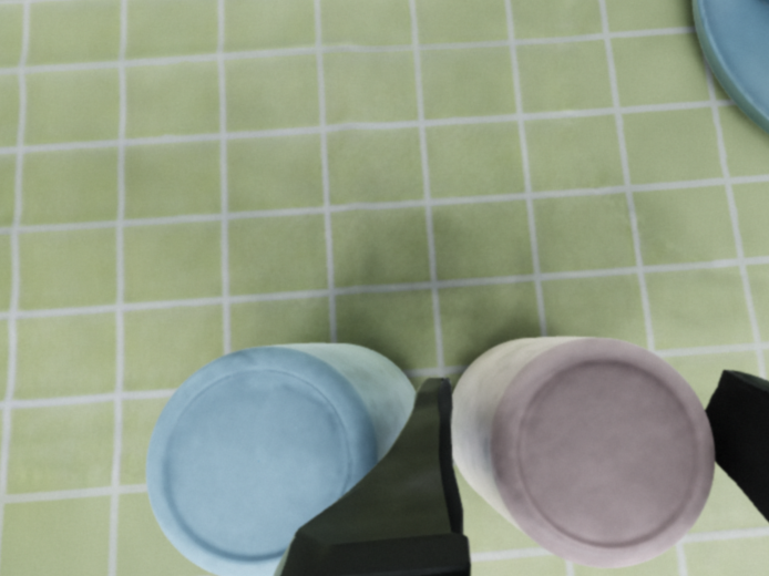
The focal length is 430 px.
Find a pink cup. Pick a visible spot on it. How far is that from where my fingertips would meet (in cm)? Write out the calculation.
Where the fingertips would meet: pixel (587, 400), depth ≈ 11.9 cm
Pink cup: pixel (561, 454), depth ≈ 10.7 cm
Ahead = object depth - fingertip depth = 10.7 - 11.9 = -1.2 cm
Right of the fingertips ≈ -1.0 cm
Down from the fingertips ≈ 1.2 cm
Distance = √(ahead² + right² + down²) = √((-1.2)² + (-1.0)² + 1.2²) = 2.0 cm
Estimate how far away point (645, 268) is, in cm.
19.9
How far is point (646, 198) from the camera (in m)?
0.203
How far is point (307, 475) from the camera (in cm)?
10.5
